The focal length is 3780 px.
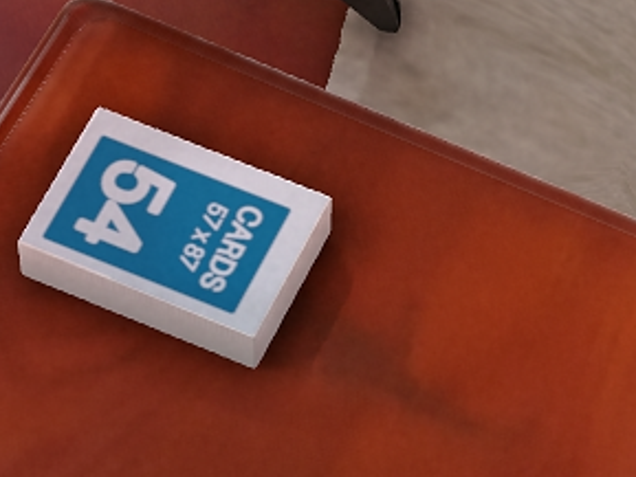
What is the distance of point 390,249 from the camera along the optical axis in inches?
44.51

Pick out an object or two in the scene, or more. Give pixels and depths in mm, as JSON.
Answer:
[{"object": "card box", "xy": [251, 240], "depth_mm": 1110}]

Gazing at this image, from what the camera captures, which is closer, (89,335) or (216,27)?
(89,335)

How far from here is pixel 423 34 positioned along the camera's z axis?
52.47 inches

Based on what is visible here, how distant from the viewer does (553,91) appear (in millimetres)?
1320

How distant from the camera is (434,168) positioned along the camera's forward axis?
114.6 centimetres

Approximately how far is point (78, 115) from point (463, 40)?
0.714 feet

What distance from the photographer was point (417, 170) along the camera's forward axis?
1.145m

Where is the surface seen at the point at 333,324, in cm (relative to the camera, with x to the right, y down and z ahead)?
(0.5, 2.5, 111.7)

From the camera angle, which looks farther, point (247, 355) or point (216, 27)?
point (216, 27)

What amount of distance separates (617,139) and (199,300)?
0.843ft

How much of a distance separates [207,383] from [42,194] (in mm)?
83

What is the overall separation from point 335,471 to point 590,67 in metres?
0.282

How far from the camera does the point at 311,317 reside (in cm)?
111.8

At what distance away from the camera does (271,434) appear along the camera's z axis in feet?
3.600

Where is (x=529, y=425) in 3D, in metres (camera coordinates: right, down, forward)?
(0.061, 0.054, 1.099)

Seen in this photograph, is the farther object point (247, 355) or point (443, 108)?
point (443, 108)

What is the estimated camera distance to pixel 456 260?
1.128 m
